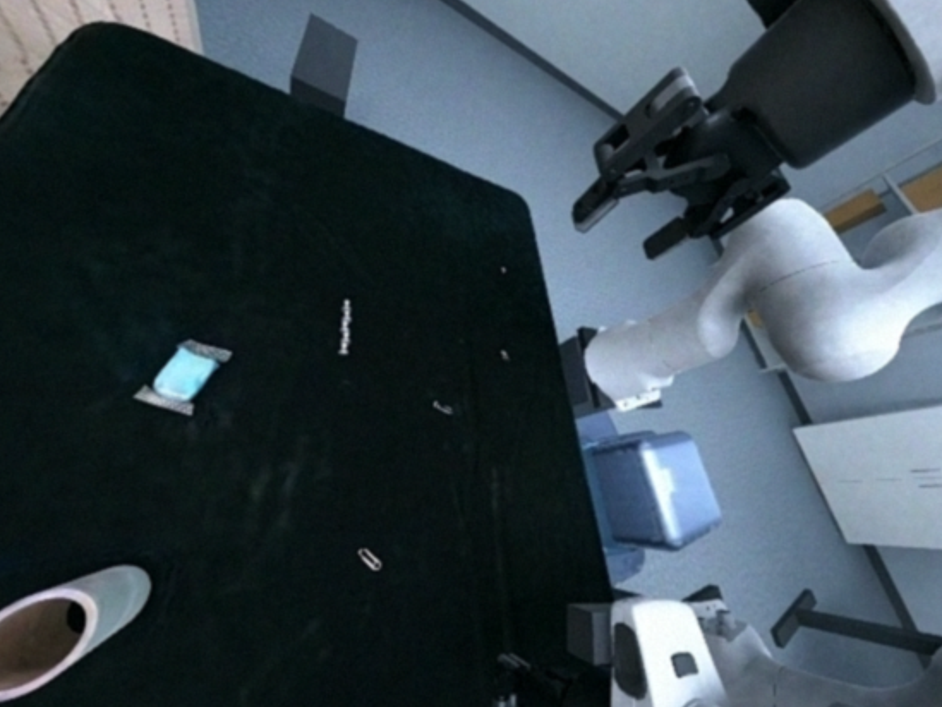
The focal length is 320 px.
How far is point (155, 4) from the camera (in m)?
0.719
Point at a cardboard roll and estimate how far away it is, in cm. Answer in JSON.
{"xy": [23, 659], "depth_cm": 18.9}
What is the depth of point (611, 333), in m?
0.634
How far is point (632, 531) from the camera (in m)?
0.647
